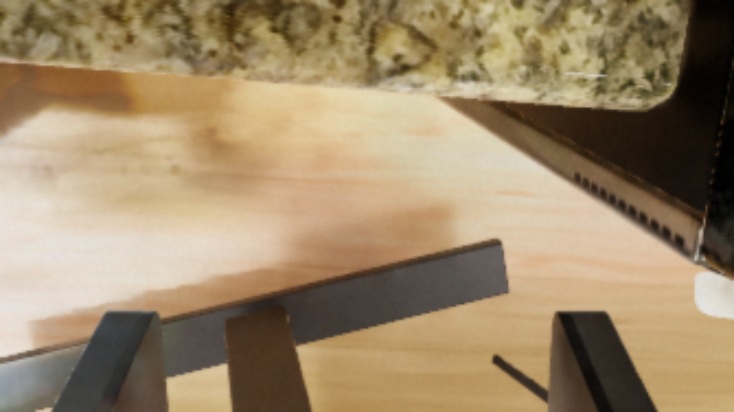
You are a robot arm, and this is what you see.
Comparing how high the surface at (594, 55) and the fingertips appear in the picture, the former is higher.
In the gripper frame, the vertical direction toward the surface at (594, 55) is down.
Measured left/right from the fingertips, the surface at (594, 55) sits 0.109 metres right.
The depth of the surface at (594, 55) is 0.434 metres.
